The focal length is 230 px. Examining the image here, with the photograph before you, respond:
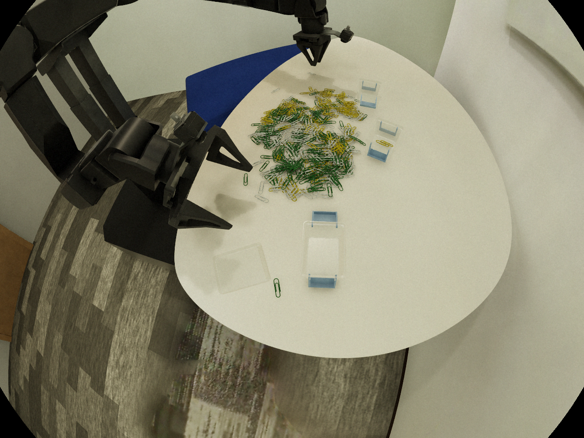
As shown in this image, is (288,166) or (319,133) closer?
(288,166)

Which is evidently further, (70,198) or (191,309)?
(191,309)

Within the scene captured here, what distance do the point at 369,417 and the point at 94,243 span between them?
1.736 meters

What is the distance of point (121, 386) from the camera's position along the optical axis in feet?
2.323

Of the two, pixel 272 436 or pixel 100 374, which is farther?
pixel 100 374

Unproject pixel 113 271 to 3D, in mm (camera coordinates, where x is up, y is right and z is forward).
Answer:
(-290, -991, 1000)

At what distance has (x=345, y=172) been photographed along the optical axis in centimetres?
40.7

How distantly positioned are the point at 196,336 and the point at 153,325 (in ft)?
0.788

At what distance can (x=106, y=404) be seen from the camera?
647 mm

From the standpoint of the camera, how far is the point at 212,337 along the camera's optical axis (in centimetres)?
83.3

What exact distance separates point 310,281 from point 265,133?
32.0cm

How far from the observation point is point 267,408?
2.248 ft

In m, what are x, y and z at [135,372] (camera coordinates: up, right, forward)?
(-0.726, -0.742, 0.750)

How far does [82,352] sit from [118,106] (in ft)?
4.321

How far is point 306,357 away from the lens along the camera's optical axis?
77.6cm

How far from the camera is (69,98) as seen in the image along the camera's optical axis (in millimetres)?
365

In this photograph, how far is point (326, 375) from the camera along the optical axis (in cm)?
73.4
